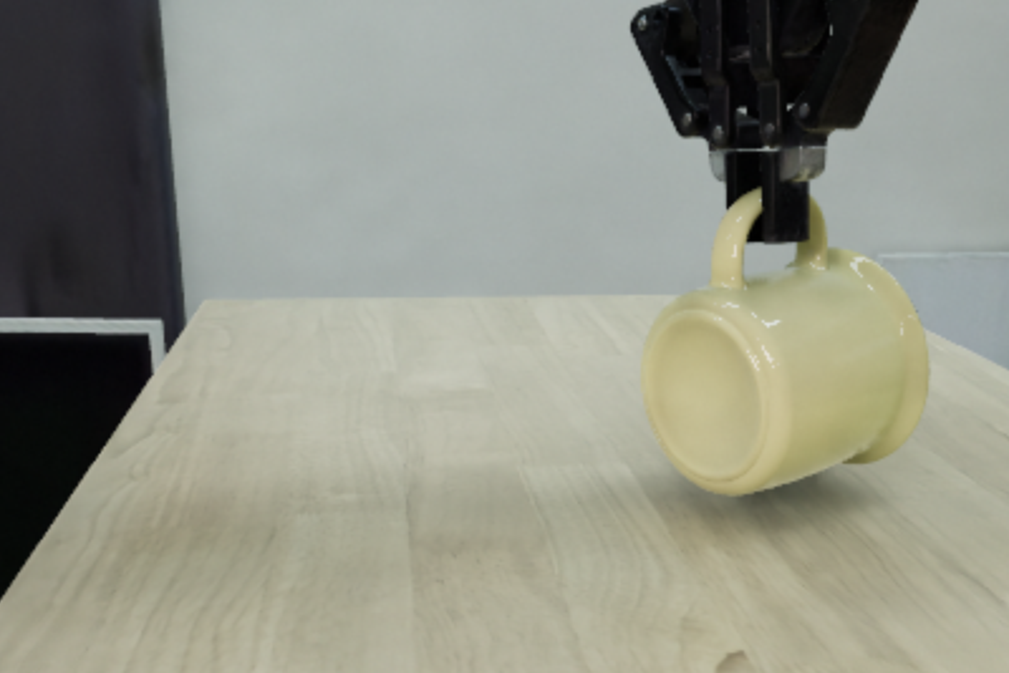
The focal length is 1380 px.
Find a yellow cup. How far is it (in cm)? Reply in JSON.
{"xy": [755, 391], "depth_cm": 53.6}
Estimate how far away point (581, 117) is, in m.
1.991
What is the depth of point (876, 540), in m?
0.542
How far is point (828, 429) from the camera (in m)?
0.547
